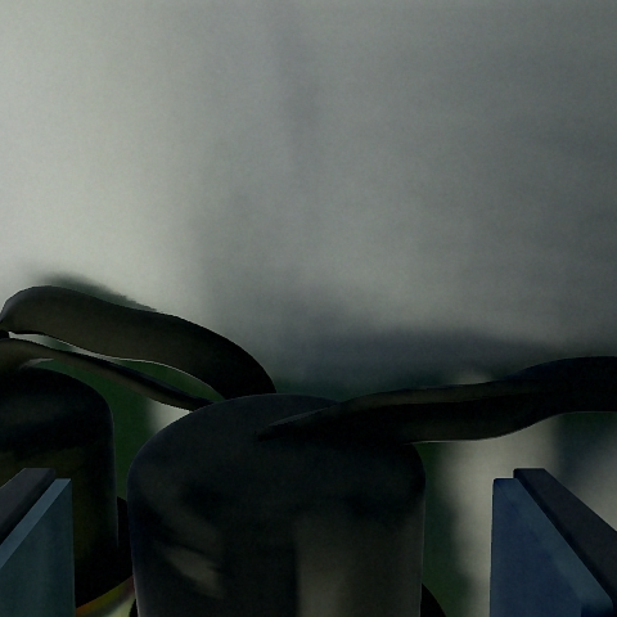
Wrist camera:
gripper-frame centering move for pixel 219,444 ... Left 10 millimeters, up 15 millimeters.
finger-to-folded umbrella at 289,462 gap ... 16 millimeters.
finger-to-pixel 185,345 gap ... 50 millimeters.
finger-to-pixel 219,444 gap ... 22 millimeters.
